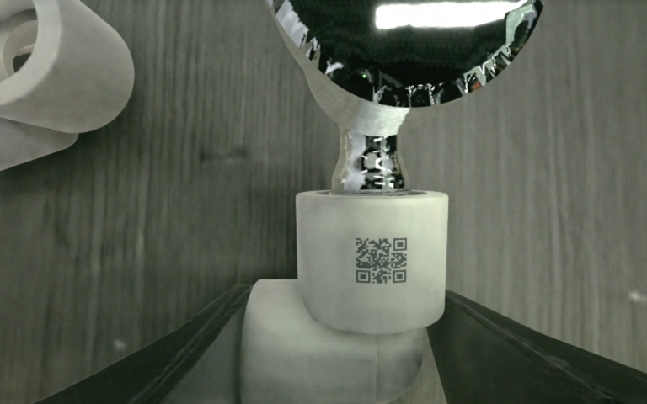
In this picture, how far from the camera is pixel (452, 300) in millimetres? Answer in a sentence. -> I'd say 89 millimetres.
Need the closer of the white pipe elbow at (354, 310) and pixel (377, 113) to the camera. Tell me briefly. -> Pixel (377, 113).
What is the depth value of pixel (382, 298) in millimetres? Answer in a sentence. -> It's roughly 72 millimetres from the lens.
